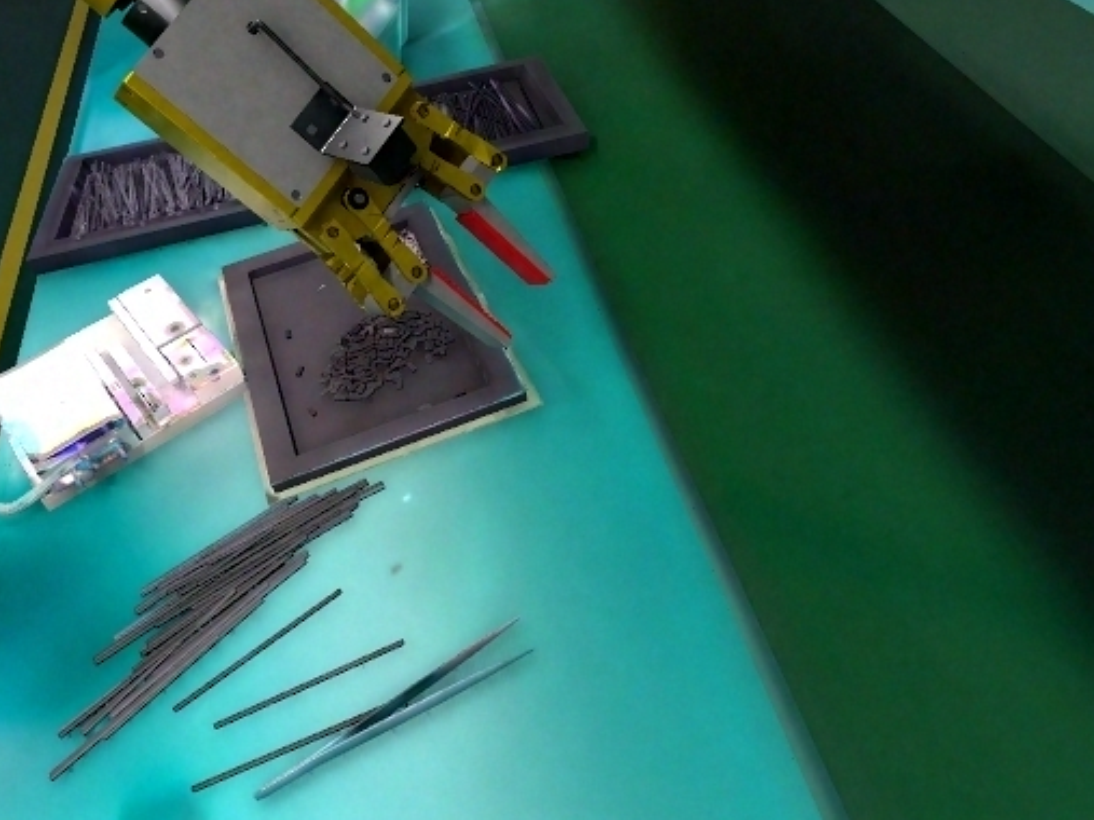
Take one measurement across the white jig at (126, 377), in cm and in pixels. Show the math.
True size ≈ 15.4 cm
Edge pixels: (11, 446), (206, 330)
Apparent size = √((206 - 11)² + (446 - 330)²) = 227 px
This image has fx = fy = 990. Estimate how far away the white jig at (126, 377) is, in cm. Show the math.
Depth = focal length · true size / apparent size = 990 · 15.4 / 227 = 67.2 cm
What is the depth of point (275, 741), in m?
0.515
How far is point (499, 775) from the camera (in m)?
0.483
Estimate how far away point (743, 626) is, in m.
0.520
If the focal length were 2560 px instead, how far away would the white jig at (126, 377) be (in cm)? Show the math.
Depth = focal length · true size / apparent size = 2560 · 15.4 / 227 = 173.7 cm
